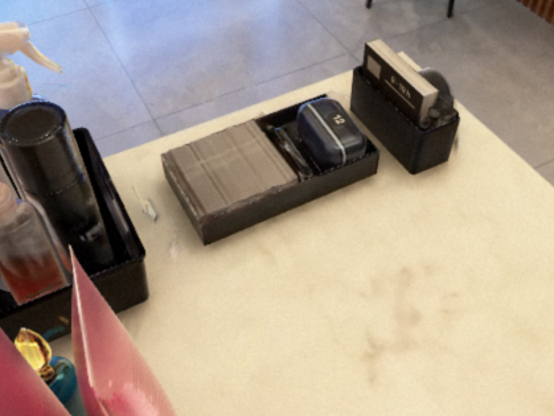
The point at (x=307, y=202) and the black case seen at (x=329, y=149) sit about 51 mm from each other.
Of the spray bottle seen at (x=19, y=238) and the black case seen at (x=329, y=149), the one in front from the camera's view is the spray bottle.
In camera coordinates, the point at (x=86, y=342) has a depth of 268 mm.
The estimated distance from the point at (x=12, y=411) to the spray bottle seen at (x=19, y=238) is 165 mm.
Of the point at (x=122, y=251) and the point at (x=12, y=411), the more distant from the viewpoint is the point at (x=122, y=251).
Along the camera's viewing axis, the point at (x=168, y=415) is 359 mm out.
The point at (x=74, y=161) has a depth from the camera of 419 mm.
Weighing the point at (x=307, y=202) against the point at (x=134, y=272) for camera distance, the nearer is the point at (x=134, y=272).
